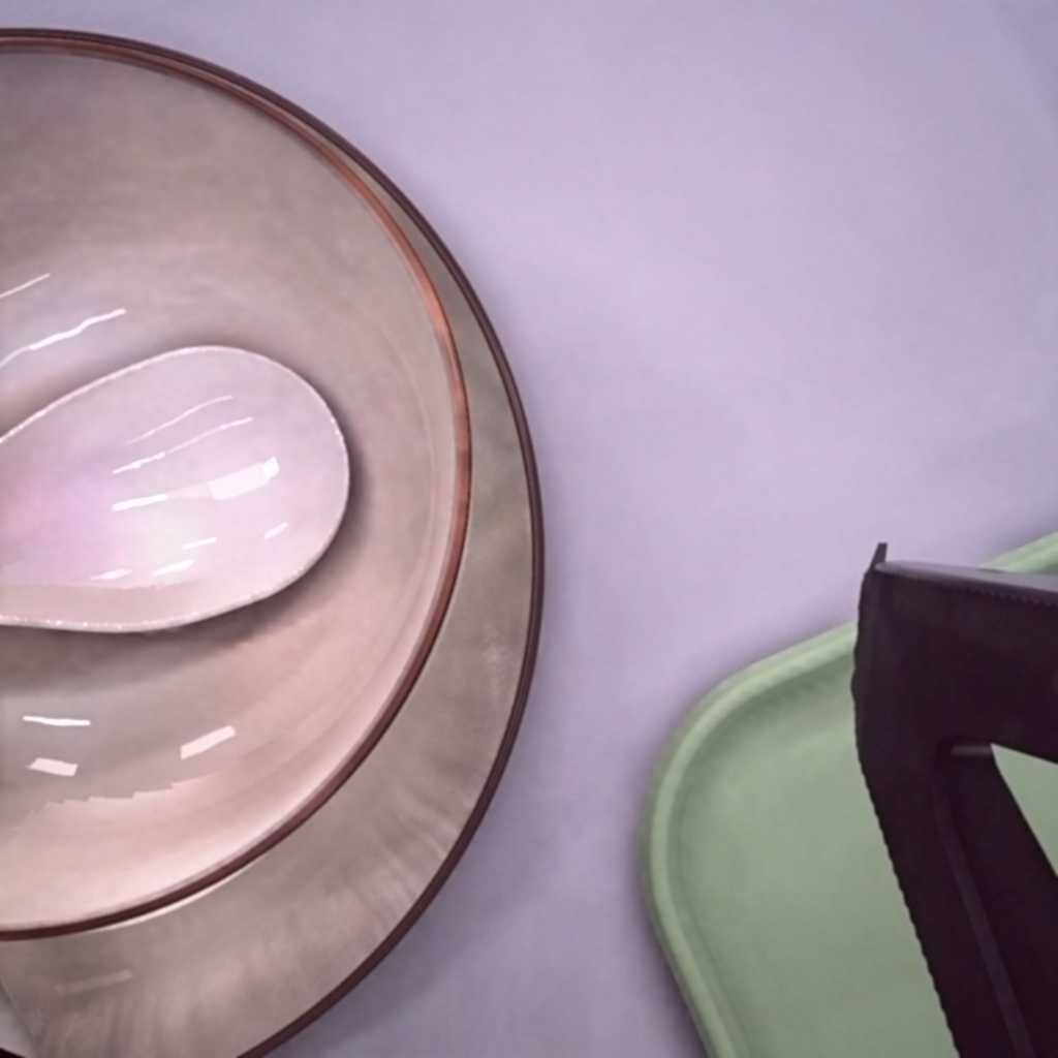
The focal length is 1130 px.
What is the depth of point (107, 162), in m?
0.18
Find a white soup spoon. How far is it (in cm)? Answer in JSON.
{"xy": [155, 505], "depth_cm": 19.0}
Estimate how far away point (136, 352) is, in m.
0.20
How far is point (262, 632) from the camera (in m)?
0.19
